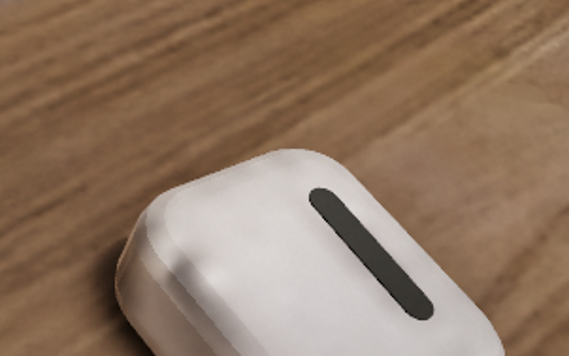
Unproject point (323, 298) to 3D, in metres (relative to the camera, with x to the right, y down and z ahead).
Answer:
(0.006, 0.017, 0.202)

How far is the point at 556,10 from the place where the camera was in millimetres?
329

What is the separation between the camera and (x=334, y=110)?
27.0 cm

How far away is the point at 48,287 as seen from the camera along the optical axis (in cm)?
21.2

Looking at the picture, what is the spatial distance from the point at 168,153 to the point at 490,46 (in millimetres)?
95

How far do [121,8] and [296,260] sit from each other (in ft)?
0.274

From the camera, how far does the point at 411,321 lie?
206 millimetres

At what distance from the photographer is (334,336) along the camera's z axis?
0.648 ft

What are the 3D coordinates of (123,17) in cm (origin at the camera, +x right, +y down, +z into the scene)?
(-3.1, -3.1, 26.5)

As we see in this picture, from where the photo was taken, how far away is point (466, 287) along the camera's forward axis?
249mm

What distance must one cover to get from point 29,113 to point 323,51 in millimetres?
71

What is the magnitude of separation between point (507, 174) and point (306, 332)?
0.094m

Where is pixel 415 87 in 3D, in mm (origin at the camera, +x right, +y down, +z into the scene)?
(27, -19, 286)

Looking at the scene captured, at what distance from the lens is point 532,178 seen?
279mm

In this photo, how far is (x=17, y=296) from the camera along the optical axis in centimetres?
20.8

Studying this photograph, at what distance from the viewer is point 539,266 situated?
0.261 m

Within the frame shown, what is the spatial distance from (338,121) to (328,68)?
0.015 meters
